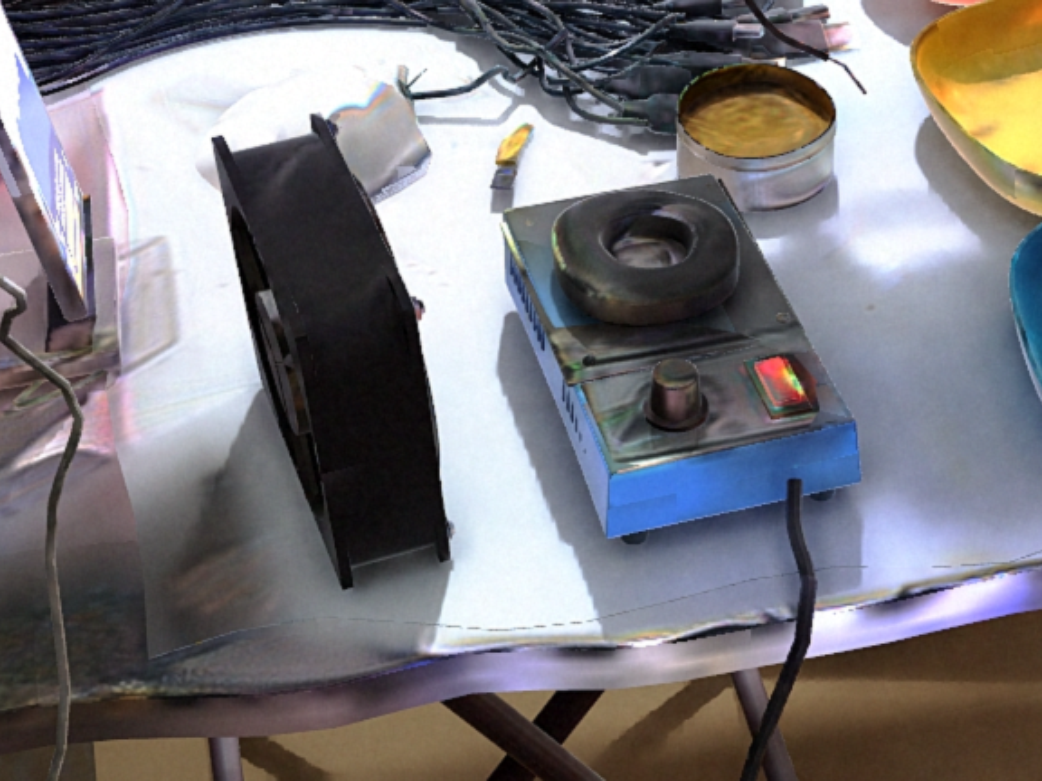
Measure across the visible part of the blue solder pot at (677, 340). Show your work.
Physical size ≈ 9.3 cm
Edges: (554, 399), (792, 305)
Size in pixels = sqrt((792 - 554)^2 + (399 - 305)^2) = 256 px
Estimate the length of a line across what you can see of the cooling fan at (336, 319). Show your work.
Physical size ≈ 14.8 cm
Edges: (294, 137), (392, 556)
Size in pixels = sqrt((392 - 294)^2 + (556 - 137)^2) = 430 px
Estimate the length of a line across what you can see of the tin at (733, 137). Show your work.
Physical size ≈ 6.5 cm
Edges: (676, 137), (833, 137)
Size in pixels = 833 - 676 = 157 px
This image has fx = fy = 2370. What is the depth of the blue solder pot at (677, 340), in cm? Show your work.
Distance = focal length * physical size / size in pixels = 2370 * 9.3 / 256 = 86.1 cm
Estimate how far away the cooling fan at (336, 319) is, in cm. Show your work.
Distance = focal length * physical size / size in pixels = 2370 * 14.8 / 430 = 81.6 cm
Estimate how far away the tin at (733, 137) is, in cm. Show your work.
Distance = focal length * physical size / size in pixels = 2370 * 6.5 / 157 = 98.1 cm
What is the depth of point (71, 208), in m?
0.916
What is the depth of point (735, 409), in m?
0.823
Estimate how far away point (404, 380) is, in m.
0.769
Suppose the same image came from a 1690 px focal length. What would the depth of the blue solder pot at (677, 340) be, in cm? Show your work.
Distance = focal length * physical size / size in pixels = 1690 * 9.3 / 256 = 61.4 cm
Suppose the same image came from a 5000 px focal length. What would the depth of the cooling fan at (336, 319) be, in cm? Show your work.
Distance = focal length * physical size / size in pixels = 5000 * 14.8 / 430 = 172.1 cm
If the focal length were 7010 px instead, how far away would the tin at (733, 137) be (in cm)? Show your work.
Distance = focal length * physical size / size in pixels = 7010 * 6.5 / 157 = 290.2 cm
